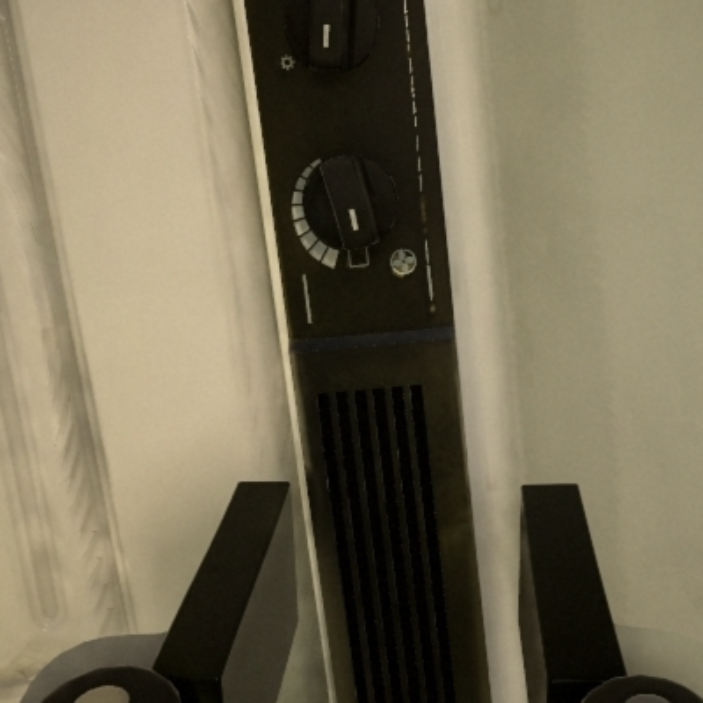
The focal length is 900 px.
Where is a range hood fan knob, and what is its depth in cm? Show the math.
Pixel: (352, 185)
Edges: (349, 154), (349, 249)
Apparent size = 249 - 154 = 95 px
Physical size: about 2.7 cm
Distance from the camera = focal length * physical size / apparent size = 900 * 2.7 / 95 = 25.6 cm
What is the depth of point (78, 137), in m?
0.27
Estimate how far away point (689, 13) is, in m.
0.18
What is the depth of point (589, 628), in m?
0.09
